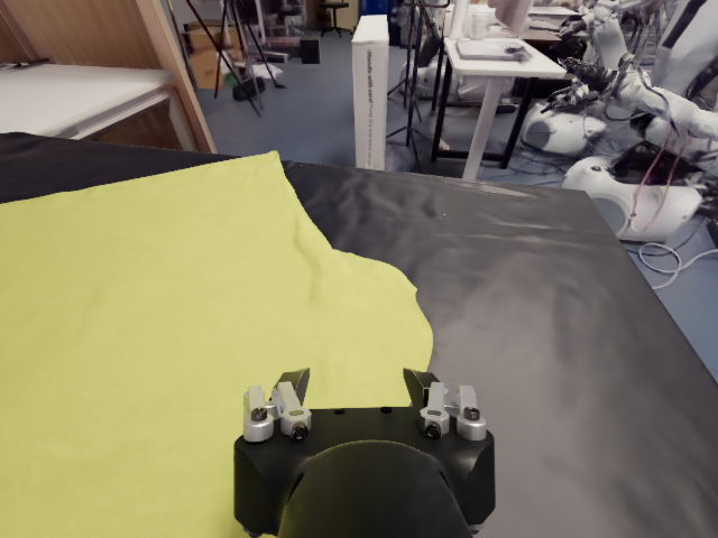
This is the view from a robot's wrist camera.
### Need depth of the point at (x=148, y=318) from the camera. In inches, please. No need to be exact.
13

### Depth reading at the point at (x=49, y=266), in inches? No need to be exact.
15

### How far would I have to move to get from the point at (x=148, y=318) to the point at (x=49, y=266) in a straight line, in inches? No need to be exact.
7

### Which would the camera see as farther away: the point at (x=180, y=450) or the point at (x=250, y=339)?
point at (x=250, y=339)

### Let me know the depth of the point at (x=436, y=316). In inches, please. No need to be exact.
13

